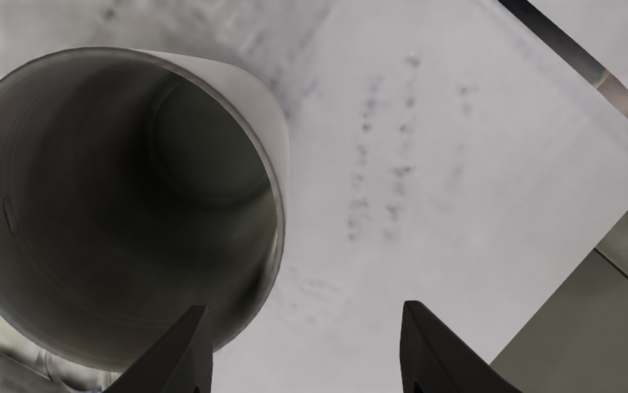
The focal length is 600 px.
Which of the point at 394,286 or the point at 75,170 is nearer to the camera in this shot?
the point at 75,170

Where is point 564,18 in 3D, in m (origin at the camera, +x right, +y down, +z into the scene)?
(0.092, -0.065, 0.221)

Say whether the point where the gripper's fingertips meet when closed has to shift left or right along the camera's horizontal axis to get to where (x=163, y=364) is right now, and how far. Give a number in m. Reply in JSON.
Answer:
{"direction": "left", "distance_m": 0.020}

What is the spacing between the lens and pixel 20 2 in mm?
237

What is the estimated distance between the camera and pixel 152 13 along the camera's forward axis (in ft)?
0.770

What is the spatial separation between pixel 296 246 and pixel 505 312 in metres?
0.095

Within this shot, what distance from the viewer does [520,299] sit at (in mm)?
258

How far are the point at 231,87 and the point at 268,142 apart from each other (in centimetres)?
1.9

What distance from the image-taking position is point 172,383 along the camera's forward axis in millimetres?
84

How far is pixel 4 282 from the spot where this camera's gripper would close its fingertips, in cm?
9.4

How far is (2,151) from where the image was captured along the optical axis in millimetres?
163

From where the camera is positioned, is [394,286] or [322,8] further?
[394,286]

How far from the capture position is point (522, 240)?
0.823 ft

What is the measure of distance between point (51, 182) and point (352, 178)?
0.114m

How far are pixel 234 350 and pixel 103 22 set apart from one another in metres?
0.151

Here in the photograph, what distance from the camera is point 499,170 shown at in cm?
24.1

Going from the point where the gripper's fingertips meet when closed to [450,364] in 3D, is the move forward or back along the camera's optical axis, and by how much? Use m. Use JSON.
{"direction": "back", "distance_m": 0.032}

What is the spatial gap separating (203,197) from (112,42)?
0.234 feet

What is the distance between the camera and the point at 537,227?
249mm

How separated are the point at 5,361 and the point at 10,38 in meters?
0.143

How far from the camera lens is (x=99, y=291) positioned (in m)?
0.185

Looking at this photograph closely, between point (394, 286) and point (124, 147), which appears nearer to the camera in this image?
point (124, 147)

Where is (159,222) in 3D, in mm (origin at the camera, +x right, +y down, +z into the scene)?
(-59, 10, 230)

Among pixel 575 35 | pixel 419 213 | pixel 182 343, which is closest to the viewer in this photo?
pixel 182 343

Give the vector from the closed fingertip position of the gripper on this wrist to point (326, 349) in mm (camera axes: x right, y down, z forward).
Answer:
(7, 43, 155)

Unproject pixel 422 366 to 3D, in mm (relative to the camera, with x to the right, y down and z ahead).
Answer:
(17, 27, 96)

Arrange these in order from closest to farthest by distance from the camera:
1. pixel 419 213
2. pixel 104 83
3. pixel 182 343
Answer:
pixel 182 343 < pixel 104 83 < pixel 419 213
